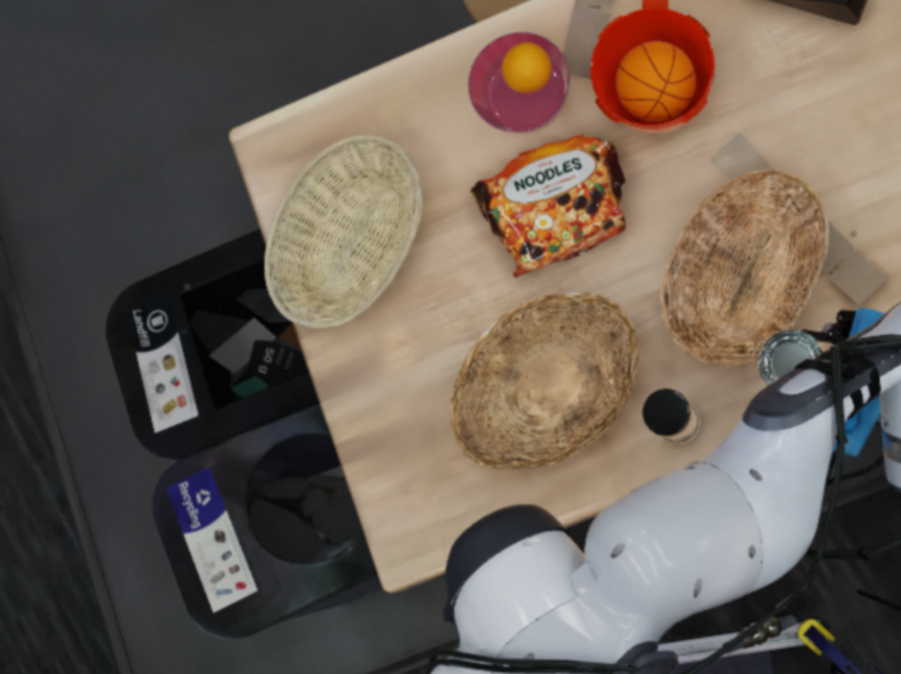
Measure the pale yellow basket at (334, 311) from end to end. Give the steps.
True size ≈ 23.8 cm
Opposite edges: (292, 322), (392, 141)
Apparent size = √((392 - 292)² + (322 - 141)²) = 207 px
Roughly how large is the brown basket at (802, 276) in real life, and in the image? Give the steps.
True size ≈ 22.8 cm
Opposite edges: (698, 360), (791, 173)
Apparent size = √((791 - 698)² + (360 - 173)²) = 209 px
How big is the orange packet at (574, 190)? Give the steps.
True size ≈ 16.4 cm
Opposite edges: (492, 234), (620, 167)
Apparent size = √((620 - 492)² + (234 - 167)²) = 144 px
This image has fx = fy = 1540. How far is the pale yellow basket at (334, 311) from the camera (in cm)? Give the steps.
Distance from the camera = focal length · true size / apparent size = 1540 · 23.8 / 207 = 177.1 cm
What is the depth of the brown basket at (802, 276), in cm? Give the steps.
Distance from the camera = focal length · true size / apparent size = 1540 · 22.8 / 209 = 168.0 cm
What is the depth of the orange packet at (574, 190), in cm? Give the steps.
Distance from the camera = focal length · true size / apparent size = 1540 · 16.4 / 144 = 175.4 cm
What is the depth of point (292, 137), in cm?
185.5
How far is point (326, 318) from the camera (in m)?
1.770
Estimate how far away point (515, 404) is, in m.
1.752
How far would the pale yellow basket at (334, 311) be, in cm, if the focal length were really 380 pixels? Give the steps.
Distance from the camera = focal length · true size / apparent size = 380 · 23.8 / 207 = 43.7 cm
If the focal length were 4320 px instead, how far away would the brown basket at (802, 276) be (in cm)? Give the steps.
Distance from the camera = focal length · true size / apparent size = 4320 · 22.8 / 209 = 471.3 cm
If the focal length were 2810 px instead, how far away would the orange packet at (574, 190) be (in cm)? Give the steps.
Distance from the camera = focal length · true size / apparent size = 2810 · 16.4 / 144 = 320.0 cm
